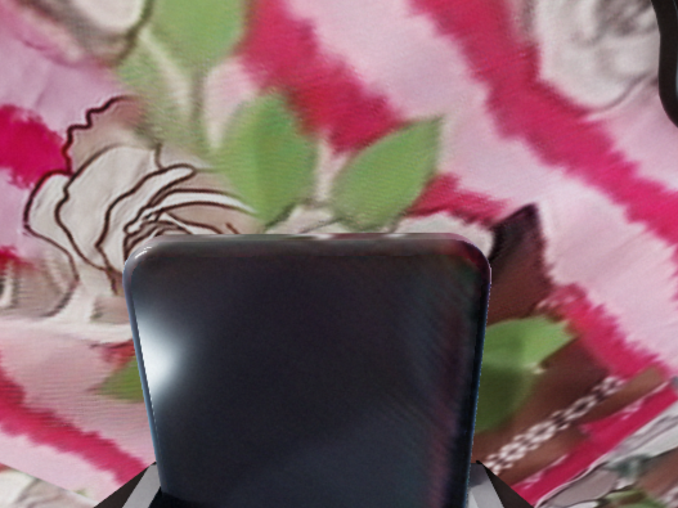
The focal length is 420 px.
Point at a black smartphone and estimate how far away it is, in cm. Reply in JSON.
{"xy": [326, 431], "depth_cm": 9.8}
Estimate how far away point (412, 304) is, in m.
0.088
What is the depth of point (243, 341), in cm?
9.0
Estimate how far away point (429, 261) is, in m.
0.085
